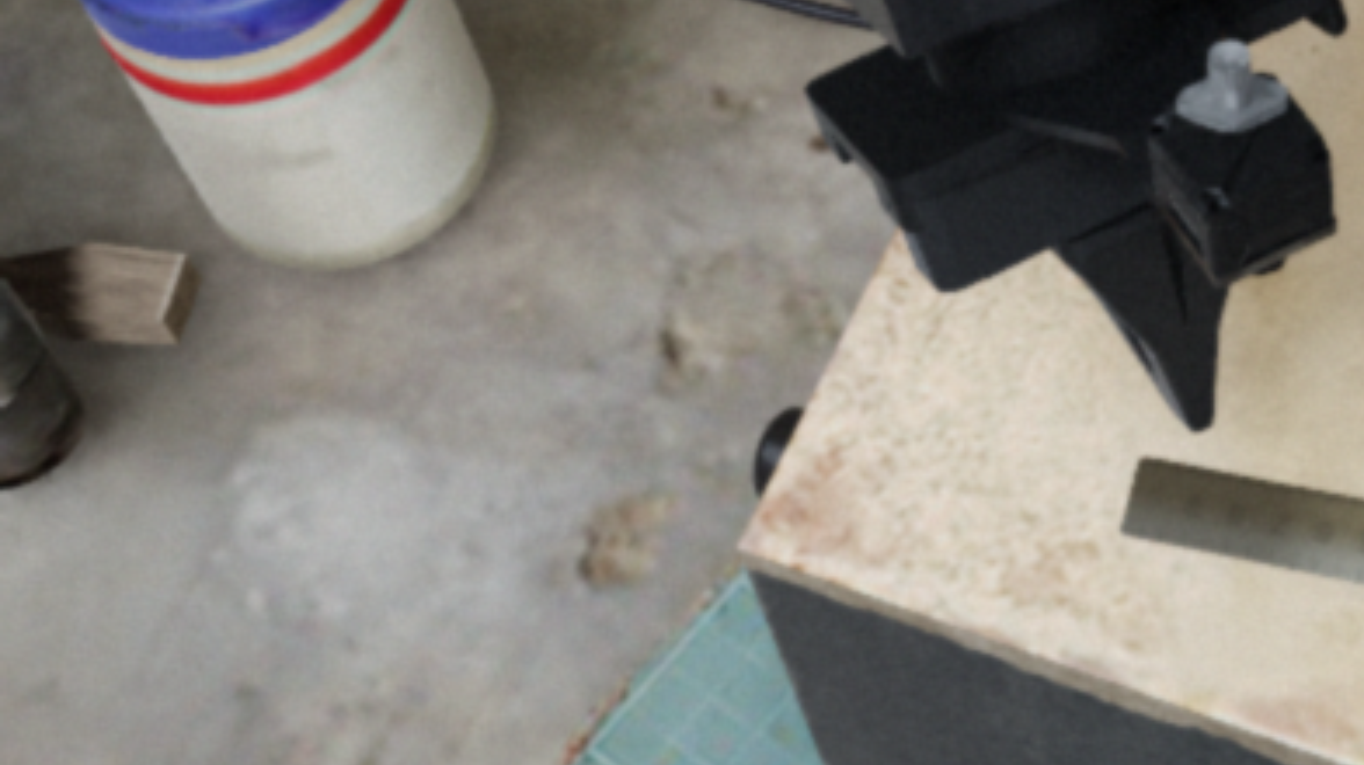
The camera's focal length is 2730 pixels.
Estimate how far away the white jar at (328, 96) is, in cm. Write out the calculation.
Real size ≈ 12.1 cm
Edges: (181, 165), (466, 32)
Size in the image = sqrt((466 - 181)^2 + (165 - 32)^2) = 315 px
Depth = focal length * real size / size in the image = 2730 * 12.1 / 315 = 104.9 cm
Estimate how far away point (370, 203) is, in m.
1.066
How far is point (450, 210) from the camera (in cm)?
110.1
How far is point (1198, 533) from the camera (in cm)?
61.9
